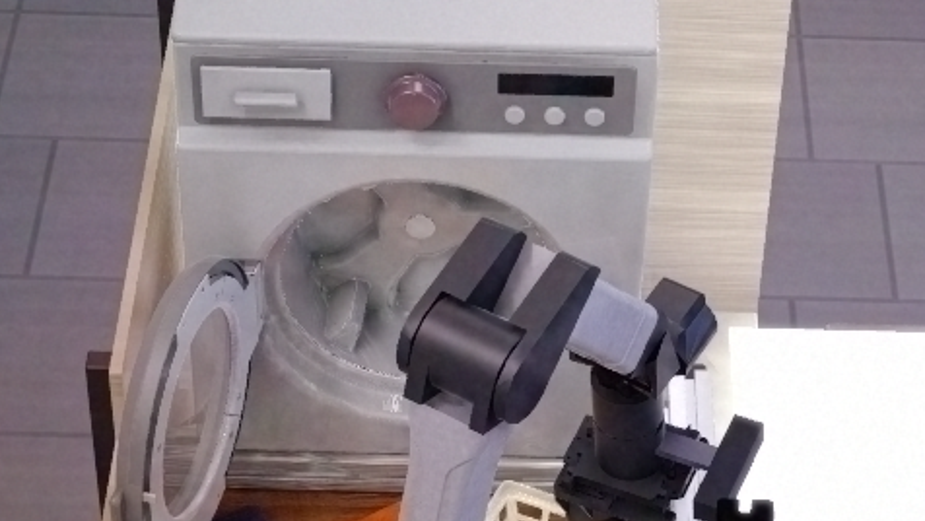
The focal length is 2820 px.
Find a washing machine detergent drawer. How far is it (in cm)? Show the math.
Pixel: (251, 98)
Endpoints: (202, 91), (330, 94)
Apparent size = √((330 - 202)² + (94 - 91)²) = 128 px
True size ≈ 9.9 cm
Depth = focal length · true size / apparent size = 2820 · 9.9 / 128 = 218.1 cm
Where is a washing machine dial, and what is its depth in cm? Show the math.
Pixel: (414, 109)
Endpoints: (382, 101), (444, 101)
Apparent size = 444 - 382 = 62 px
True size ≈ 4.8 cm
Depth = focal length · true size / apparent size = 2820 · 4.8 / 62 = 218.3 cm
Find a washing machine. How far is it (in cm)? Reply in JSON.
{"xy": [519, 105], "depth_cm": 221.6}
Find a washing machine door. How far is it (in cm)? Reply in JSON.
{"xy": [193, 323], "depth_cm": 216.3}
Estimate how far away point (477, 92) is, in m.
2.21
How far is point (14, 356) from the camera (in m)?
3.81
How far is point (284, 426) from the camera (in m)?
2.42
